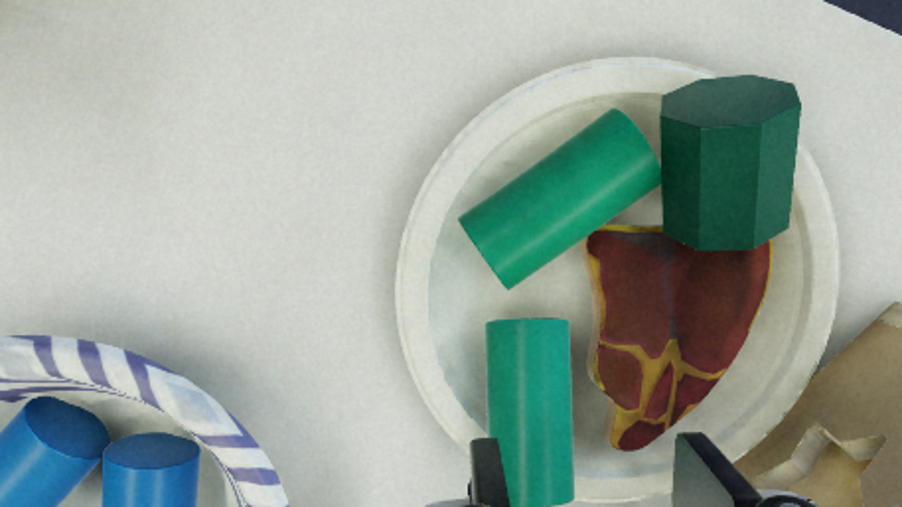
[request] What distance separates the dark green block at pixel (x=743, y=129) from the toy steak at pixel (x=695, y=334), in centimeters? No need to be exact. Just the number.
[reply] 8
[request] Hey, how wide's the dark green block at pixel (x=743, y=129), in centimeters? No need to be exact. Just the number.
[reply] 4
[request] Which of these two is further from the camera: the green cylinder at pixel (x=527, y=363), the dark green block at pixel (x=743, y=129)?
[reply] green cylinder
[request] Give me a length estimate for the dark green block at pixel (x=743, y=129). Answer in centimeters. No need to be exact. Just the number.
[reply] 5
